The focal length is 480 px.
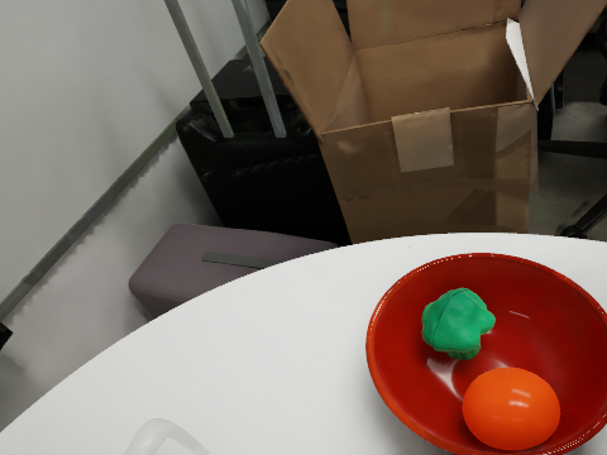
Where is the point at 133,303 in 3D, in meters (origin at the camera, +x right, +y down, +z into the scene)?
(-0.401, 0.180, 1.122)

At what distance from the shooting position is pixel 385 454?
335 millimetres

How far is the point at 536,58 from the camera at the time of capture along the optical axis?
1.829ft

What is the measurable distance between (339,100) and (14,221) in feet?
1.997

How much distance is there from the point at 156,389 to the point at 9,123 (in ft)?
2.073

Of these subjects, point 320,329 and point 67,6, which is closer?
point 320,329

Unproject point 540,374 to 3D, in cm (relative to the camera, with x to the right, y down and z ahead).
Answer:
(17.0, 10.5, 34.2)

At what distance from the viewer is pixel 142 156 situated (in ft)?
3.583

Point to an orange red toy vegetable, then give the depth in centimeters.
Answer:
[495, 403], 29.0 centimeters

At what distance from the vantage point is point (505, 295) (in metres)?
0.375

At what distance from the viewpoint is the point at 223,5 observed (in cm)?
132.9

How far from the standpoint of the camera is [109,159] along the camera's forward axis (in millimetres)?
1014

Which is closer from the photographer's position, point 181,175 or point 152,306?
point 152,306

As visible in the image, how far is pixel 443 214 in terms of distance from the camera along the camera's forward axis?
0.662 meters

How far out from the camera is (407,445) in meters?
0.336

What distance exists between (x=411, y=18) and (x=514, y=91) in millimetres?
211

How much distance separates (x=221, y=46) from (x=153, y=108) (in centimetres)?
33.9

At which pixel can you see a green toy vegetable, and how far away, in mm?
(457, 307), 337 mm

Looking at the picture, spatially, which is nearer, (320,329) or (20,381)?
(320,329)
